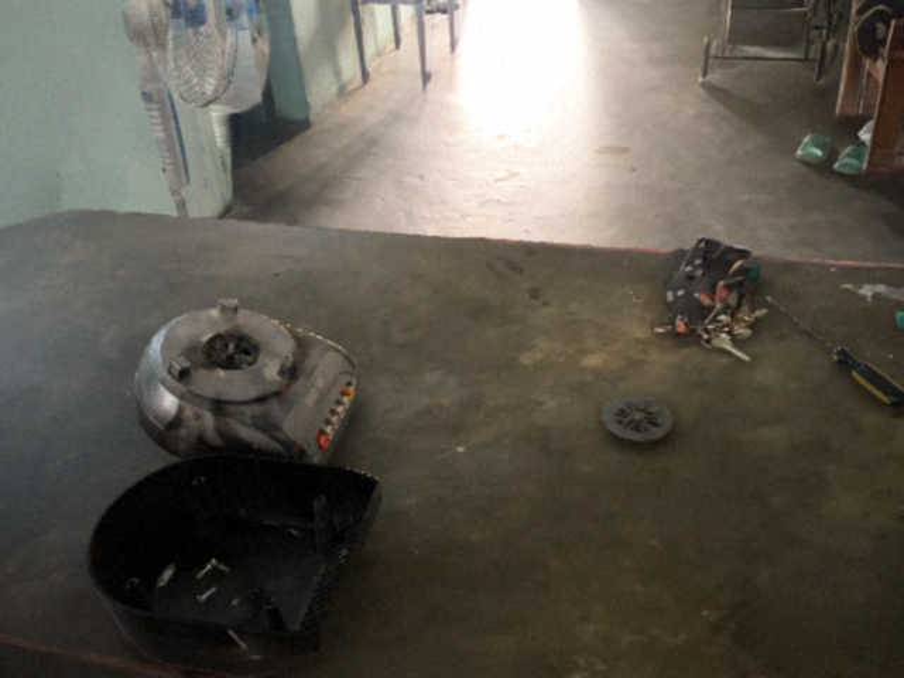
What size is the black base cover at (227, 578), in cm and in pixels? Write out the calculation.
Actual span: about 15.9 cm
Opposite edges: (215, 673), (243, 454)
Span in pixels = sqrt((243 - 215)^2 + (673 - 454)^2) = 221 px
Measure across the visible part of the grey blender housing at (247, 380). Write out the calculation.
Actual span: about 18.4 cm
Opposite edges: (135, 376), (358, 385)
Span in pixels = sqrt((358 - 135)^2 + (385 - 376)^2) = 223 px
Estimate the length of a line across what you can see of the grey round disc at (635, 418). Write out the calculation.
Actual span: about 5.8 cm
Opposite edges: (601, 418), (671, 418)
Span in pixels = 671 - 601 = 70 px
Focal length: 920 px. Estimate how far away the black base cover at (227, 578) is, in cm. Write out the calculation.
Distance from the camera = focal length * actual span / span in pixels = 920 * 15.9 / 221 = 66.2 cm
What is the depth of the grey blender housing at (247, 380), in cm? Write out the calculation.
Distance from the camera = focal length * actual span / span in pixels = 920 * 18.4 / 223 = 75.9 cm
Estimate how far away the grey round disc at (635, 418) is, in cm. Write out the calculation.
Distance from the camera = focal length * actual span / span in pixels = 920 * 5.8 / 70 = 76.2 cm
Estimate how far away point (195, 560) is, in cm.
68.5
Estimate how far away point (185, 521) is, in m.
0.709
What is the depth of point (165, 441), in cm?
72.9
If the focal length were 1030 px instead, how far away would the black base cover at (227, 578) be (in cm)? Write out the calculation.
Distance from the camera = focal length * actual span / span in pixels = 1030 * 15.9 / 221 = 74.1 cm
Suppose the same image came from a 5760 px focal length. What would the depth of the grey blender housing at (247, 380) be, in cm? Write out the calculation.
Distance from the camera = focal length * actual span / span in pixels = 5760 * 18.4 / 223 = 475.3 cm
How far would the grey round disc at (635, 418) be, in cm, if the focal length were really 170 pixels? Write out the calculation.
Distance from the camera = focal length * actual span / span in pixels = 170 * 5.8 / 70 = 14.1 cm
